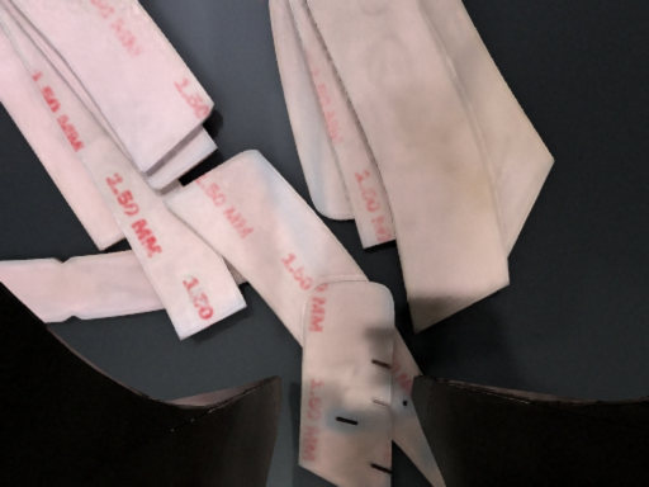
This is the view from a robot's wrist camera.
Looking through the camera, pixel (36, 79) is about eleven centimetres away.
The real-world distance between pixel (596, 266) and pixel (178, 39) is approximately twenty-two centimetres.
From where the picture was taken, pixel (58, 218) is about eleven centimetres away.
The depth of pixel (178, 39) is eleven centimetres.
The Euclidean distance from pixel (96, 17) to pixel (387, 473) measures twenty-three centimetres.
